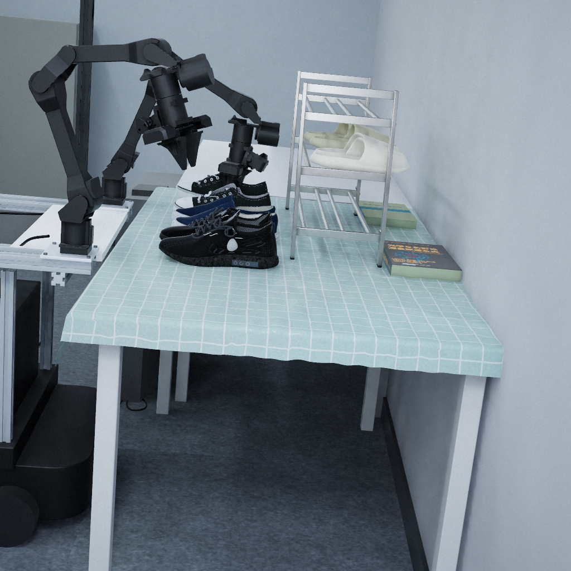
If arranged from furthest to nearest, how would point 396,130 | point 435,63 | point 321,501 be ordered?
1. point 396,130
2. point 435,63
3. point 321,501

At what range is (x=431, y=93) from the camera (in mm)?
2940

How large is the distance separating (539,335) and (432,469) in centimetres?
89.1

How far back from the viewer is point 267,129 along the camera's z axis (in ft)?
8.803

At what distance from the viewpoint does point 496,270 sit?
6.106 ft

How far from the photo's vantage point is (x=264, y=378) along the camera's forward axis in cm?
360.0

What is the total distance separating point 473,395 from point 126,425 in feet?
5.092

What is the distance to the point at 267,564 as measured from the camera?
2.361 metres

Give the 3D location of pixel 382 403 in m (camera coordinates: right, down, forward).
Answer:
(0.336, 0.409, 3.305)

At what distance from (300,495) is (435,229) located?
2.765ft

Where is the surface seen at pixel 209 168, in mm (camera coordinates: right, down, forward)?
(-278, -430, 3525)

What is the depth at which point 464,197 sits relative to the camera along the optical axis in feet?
7.409

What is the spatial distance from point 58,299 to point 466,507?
279.5 cm

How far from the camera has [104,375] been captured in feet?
5.860

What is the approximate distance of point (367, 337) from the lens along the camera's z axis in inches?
68.33

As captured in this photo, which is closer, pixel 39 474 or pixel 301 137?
pixel 301 137

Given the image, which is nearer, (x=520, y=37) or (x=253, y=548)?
(x=520, y=37)
